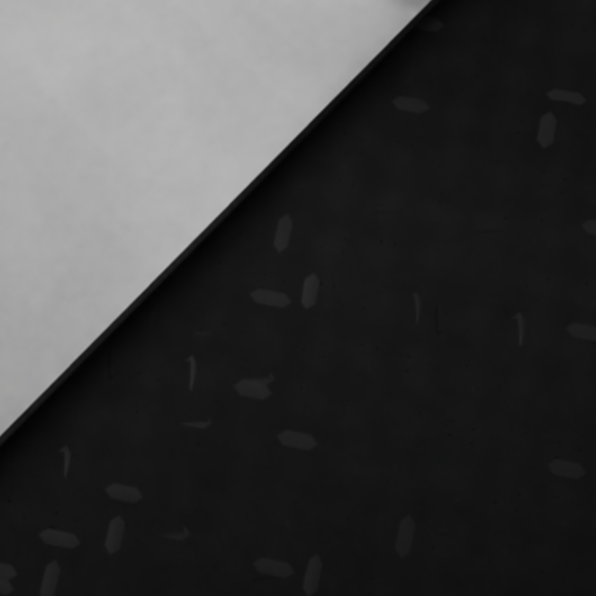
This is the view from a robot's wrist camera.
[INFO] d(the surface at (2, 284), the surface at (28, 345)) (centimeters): 1
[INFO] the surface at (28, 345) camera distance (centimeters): 13
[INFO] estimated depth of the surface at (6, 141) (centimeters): 13
